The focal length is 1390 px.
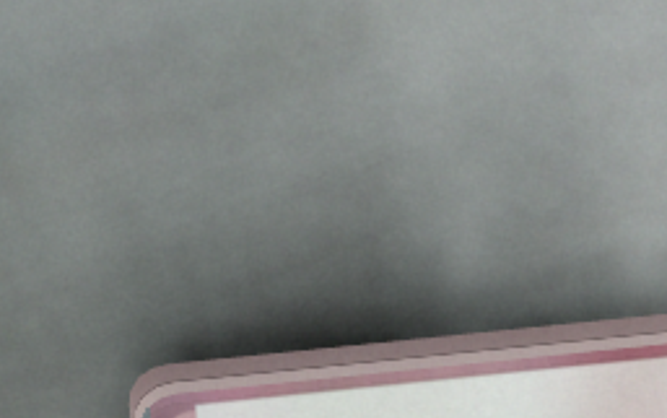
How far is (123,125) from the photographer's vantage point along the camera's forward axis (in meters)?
0.146

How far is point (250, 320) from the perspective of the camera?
15.4 centimetres

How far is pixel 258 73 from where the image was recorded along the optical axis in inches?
5.67

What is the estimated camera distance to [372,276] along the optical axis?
0.498 ft

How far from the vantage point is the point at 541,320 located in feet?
0.504

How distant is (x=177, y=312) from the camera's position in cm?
15.3

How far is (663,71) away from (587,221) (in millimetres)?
18

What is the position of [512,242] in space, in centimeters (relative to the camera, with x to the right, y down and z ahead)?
(2.0, 0.4, 15.0)

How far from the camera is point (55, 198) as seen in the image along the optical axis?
0.149m

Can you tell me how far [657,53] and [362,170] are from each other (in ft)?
0.109

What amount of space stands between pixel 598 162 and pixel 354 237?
0.090ft

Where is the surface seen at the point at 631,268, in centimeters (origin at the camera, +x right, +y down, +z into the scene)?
(3.3, 0.7, 15.1)

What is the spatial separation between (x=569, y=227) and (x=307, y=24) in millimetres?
36

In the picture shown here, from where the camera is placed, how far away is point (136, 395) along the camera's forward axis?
152mm

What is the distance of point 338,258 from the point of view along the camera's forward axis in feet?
0.495

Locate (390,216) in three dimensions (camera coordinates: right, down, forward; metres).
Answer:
(0.006, 0.001, 0.149)
